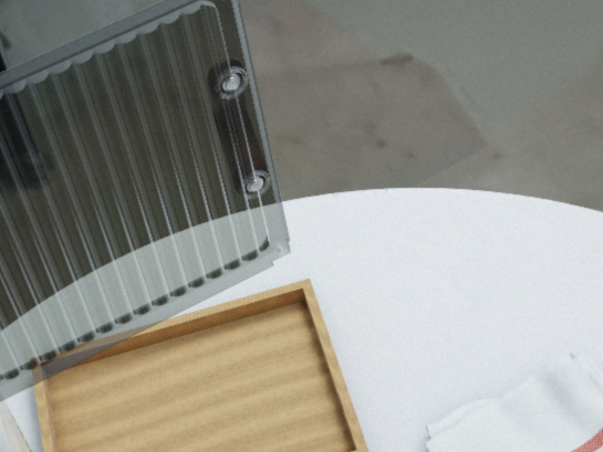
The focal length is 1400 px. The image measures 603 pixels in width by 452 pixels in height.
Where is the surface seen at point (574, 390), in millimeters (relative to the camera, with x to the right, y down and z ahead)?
(201, 121, 1045)

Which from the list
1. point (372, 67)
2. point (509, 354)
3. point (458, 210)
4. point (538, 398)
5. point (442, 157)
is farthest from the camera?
point (372, 67)

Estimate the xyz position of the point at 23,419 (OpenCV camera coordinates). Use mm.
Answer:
(-227, 158, 1146)

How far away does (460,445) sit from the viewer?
1038 mm

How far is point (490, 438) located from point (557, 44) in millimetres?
1505

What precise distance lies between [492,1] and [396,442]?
158.3 centimetres

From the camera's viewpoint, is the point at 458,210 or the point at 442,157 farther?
the point at 442,157

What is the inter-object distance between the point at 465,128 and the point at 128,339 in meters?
1.274

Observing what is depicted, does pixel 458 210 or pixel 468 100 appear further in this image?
pixel 468 100

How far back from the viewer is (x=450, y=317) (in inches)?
45.47

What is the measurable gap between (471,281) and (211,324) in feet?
0.720

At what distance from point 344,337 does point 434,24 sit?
144.8 cm

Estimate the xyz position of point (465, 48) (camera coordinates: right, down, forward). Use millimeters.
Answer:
(287, -313, 2464)

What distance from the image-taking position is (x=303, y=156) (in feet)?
7.694

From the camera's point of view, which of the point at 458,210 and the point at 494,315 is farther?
the point at 458,210

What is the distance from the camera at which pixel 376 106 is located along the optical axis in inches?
94.44

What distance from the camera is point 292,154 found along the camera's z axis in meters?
2.352

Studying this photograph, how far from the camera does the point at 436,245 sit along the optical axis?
120.7 cm

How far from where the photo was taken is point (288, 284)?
1.169 metres

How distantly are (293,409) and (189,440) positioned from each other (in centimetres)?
8.5

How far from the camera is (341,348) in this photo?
1150 millimetres

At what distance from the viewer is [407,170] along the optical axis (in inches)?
90.15

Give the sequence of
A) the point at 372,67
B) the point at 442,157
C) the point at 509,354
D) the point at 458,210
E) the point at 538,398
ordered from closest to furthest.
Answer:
1. the point at 538,398
2. the point at 509,354
3. the point at 458,210
4. the point at 442,157
5. the point at 372,67
